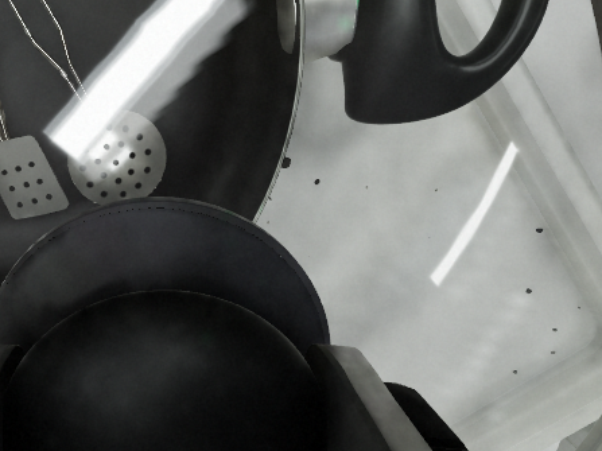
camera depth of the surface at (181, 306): 6.4cm
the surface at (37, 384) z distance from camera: 5.9cm
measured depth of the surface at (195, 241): 7.9cm
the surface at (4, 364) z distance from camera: 6.4cm
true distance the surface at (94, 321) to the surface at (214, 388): 1.6cm
